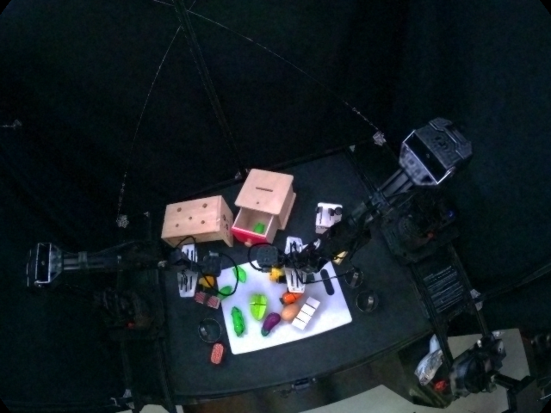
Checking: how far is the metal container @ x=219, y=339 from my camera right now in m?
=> 0.586
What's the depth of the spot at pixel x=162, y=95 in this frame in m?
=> 0.541
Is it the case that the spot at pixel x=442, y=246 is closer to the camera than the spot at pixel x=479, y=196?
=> no
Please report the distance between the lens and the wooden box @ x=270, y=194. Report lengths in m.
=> 0.719
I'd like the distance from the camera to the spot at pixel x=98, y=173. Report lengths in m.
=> 0.663
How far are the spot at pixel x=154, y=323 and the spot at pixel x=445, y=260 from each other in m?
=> 0.985
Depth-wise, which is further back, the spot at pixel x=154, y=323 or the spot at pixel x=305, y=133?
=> spot at pixel x=305, y=133
